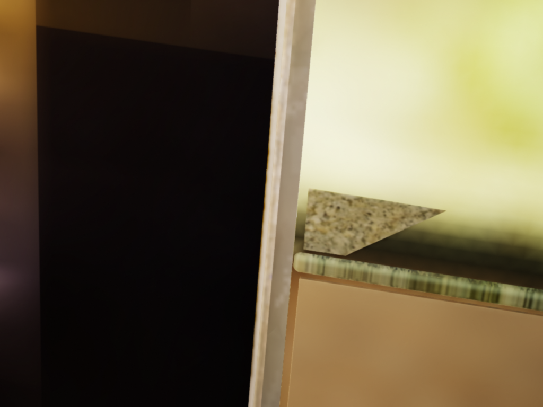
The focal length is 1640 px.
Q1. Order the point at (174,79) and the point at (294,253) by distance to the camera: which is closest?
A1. the point at (294,253)

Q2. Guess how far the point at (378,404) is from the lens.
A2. 2.30 m

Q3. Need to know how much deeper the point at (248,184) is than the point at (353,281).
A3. 0.57 m

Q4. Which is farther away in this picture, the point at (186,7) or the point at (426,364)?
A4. the point at (186,7)

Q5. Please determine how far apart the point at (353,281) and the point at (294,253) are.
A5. 0.09 m

